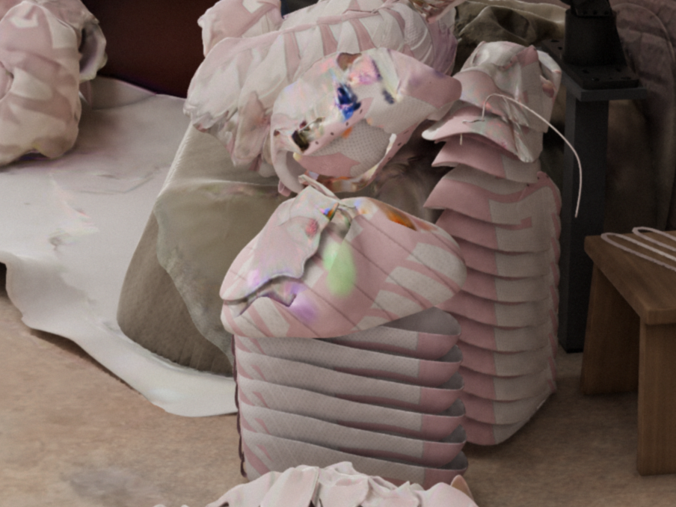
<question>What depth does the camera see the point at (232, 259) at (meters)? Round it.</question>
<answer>2.8</answer>
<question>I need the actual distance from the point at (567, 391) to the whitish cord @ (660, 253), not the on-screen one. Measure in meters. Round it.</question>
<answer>0.2</answer>
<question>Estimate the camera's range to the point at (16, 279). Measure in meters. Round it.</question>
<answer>3.0</answer>
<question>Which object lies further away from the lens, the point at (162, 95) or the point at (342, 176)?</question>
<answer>point at (162, 95)</answer>
